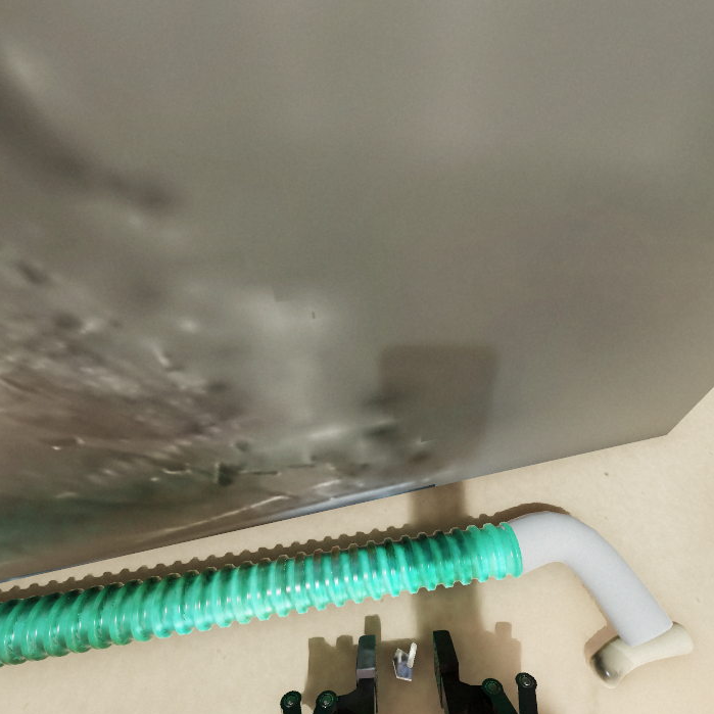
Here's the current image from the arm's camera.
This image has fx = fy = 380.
To grasp the green ribbed hose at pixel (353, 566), the jaws have to slide left.
In this image, the spot at pixel (674, 394) sits on the gripper's right.
In the tool frame, the spot at pixel (353, 474) is offset from the fingertips by 0.02 m to the left, 0.07 m up and 0.03 m forward.
